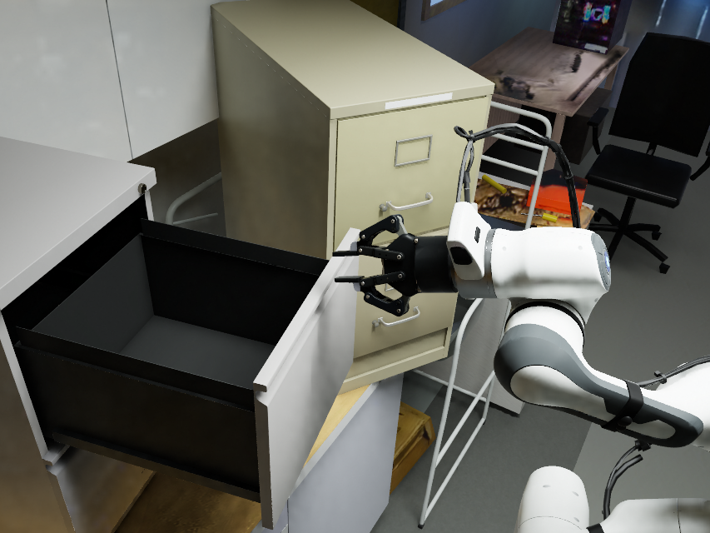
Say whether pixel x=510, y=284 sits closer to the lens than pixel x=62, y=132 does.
yep
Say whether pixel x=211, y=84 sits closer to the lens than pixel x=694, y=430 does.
nope
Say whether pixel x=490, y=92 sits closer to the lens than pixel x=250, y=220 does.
yep
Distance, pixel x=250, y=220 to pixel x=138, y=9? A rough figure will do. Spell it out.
fifty-nine centimetres
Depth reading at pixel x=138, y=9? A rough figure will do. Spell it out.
one hundred fifty-two centimetres
